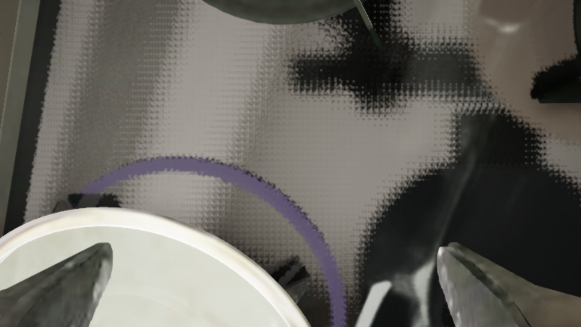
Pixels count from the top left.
> Check: pixel 457,224 nearer than 10 cm to camera? Write 1 for yes and 0 for no.
0
> Could you tell me how far apart pixel 144,120 and pixel 399,154 really are? Tell me briefly.
About 13.2 cm.
> What's the distance from my viewpoint to pixel 337,52? Tell me briefly.
It's 27.6 cm away.
